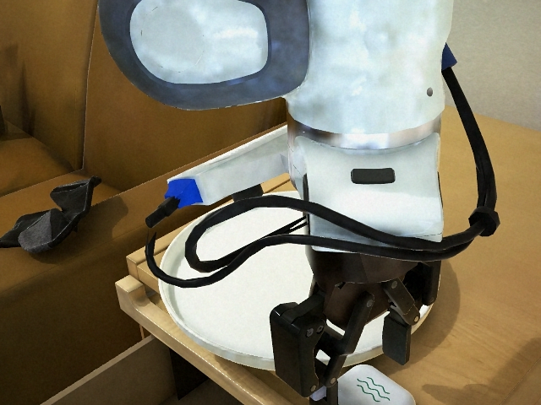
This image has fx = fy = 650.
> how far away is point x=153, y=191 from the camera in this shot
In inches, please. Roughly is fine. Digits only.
34
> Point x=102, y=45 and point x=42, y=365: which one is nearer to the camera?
point x=42, y=365
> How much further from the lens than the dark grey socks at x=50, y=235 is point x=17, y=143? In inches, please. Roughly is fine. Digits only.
33
